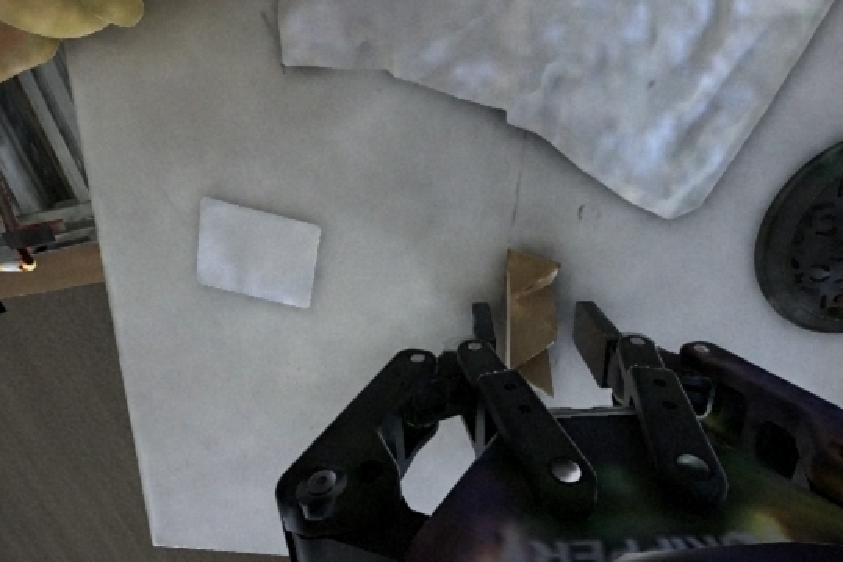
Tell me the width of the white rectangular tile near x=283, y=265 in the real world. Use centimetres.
5.1 cm wide.

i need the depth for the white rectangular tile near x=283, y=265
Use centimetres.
The white rectangular tile near x=283, y=265 sits about 17.1 cm away.

